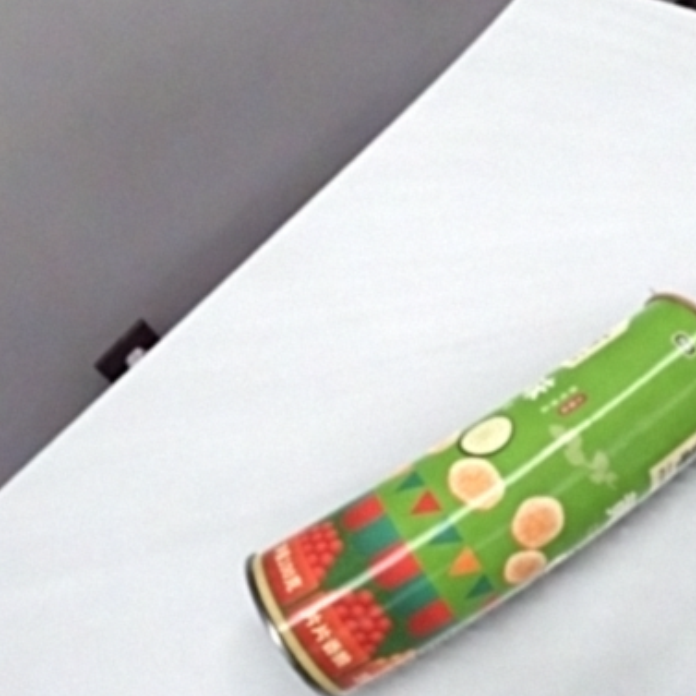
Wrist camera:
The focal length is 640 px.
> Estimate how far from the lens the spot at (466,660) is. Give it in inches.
10 inches
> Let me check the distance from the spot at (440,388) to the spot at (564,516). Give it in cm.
11 centimeters
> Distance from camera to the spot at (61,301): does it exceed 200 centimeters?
No
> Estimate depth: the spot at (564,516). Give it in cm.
21 centimeters
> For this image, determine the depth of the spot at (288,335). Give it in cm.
35 centimeters
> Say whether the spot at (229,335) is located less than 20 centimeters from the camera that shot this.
No
